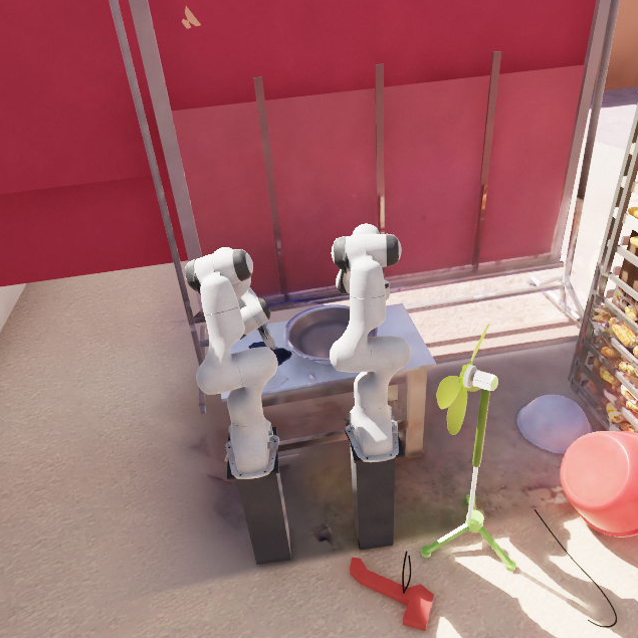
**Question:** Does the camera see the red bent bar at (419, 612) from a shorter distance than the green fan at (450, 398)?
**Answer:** no

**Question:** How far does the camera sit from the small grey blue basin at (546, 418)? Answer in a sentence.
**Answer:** In camera coordinates, the small grey blue basin at (546, 418) has a depth of 2.56 m.

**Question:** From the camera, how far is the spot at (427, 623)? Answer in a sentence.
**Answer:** From where the picture was taken, the spot at (427, 623) is about 1.94 m away.

